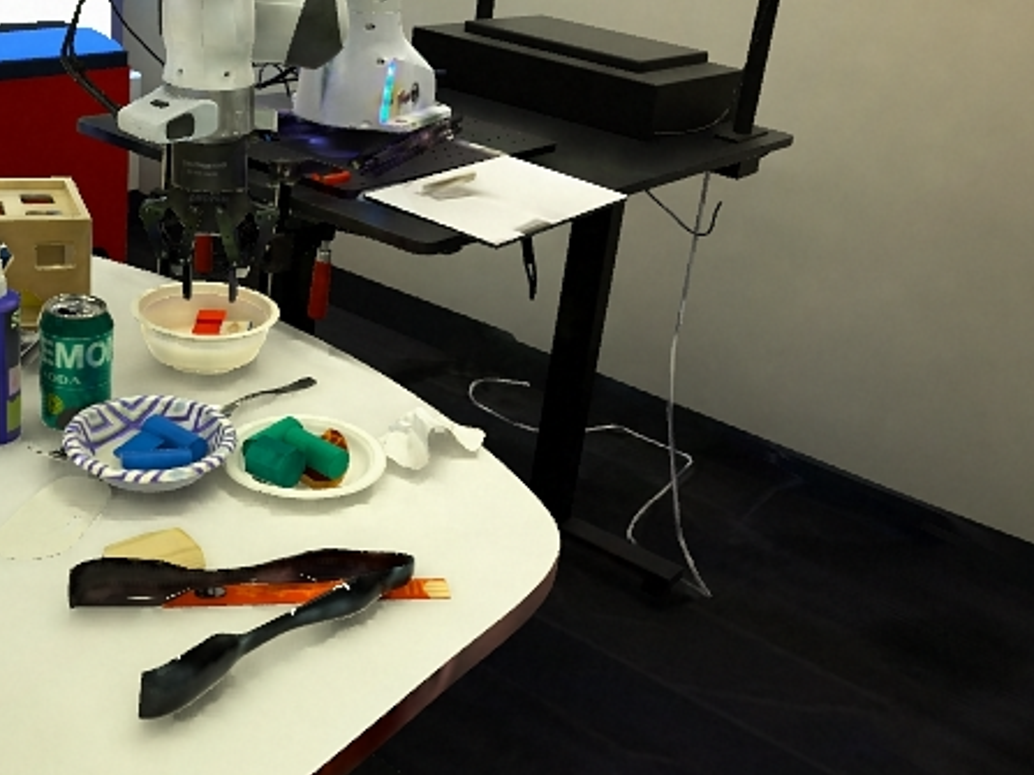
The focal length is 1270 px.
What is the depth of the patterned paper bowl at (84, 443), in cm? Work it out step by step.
Real size ≈ 14.7 cm
Edge pixels: (63, 444), (235, 444)
Apparent size = 235 - 63 = 172 px
Depth = focal length × real size / apparent size = 1270 × 14.7 / 172 = 108.5 cm
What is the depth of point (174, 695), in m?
0.842
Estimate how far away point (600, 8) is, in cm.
282.9
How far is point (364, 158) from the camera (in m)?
1.539
